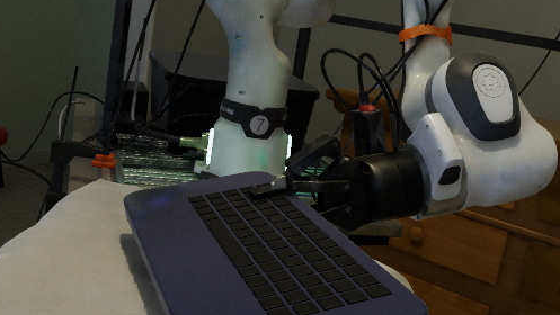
1. Distance, pixel [211, 75] to pixel [1, 304]? (in m) Just the number.
1.02
2. Is it pixel [211, 75] or pixel [504, 95] that's farther from the camera?
pixel [211, 75]
3. Please compare pixel [1, 304] and pixel [499, 260] and say which is nearer to the camera.
pixel [1, 304]
